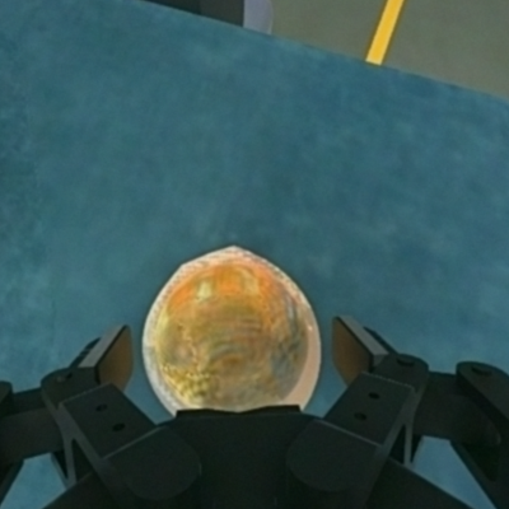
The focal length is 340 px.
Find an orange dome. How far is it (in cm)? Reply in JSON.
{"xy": [238, 314], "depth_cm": 12.6}
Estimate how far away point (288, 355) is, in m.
0.13
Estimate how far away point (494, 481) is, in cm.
8.3
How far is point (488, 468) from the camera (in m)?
0.09
